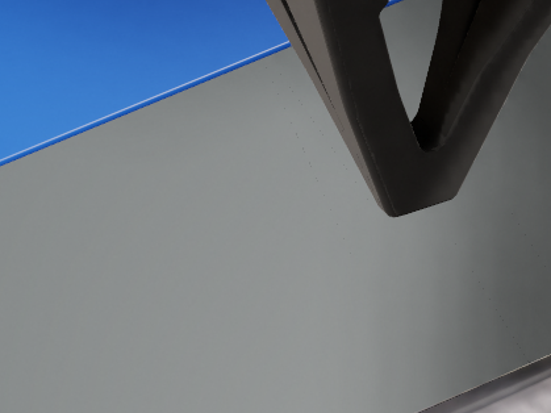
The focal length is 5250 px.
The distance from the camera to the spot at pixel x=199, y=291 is 118.4cm.
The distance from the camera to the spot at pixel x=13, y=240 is 118.5cm.
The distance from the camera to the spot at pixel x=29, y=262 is 118.3cm.
